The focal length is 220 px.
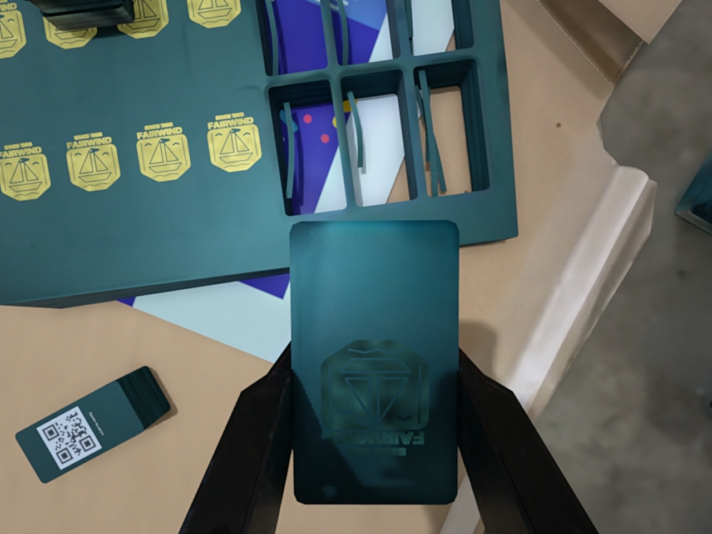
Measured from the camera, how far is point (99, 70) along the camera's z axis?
0.461 ft

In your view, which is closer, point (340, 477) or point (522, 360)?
point (340, 477)

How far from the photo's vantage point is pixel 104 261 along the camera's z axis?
0.144 meters

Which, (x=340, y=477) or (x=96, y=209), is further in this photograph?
(x=96, y=209)

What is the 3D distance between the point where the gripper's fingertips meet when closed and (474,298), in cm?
11.1

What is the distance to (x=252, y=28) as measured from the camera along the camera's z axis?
139 mm

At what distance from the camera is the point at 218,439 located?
0.566 ft

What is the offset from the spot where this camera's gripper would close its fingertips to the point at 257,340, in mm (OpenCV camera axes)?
(-81, 32, 71)

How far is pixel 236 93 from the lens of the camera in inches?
5.52

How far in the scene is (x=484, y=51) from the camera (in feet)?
0.454

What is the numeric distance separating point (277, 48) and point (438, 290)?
0.636ft

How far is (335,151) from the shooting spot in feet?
0.530

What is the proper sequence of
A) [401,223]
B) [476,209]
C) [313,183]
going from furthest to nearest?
1. [313,183]
2. [476,209]
3. [401,223]

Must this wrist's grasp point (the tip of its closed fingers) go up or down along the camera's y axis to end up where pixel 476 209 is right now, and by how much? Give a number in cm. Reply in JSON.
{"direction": "up", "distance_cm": 6.1}

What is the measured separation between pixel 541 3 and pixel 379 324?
0.263 metres

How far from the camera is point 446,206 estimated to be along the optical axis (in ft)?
0.464

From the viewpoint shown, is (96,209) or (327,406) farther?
(96,209)

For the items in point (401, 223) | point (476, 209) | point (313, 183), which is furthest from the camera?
point (313, 183)

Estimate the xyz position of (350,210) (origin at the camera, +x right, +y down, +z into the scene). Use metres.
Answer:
(-0.004, -0.037, 0.142)

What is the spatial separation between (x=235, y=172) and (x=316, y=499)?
166mm

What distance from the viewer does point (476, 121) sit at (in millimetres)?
146

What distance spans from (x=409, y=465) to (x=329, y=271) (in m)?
0.065

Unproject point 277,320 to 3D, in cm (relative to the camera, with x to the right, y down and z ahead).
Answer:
(-6.0, 4.0, 16.6)

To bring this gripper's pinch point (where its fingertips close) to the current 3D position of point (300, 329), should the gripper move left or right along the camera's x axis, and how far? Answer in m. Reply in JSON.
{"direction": "left", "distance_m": 0.023}

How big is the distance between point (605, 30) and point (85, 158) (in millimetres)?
373

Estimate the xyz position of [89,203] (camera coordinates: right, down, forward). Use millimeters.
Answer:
(-174, -42, 143)

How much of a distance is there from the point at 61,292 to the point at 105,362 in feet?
0.208
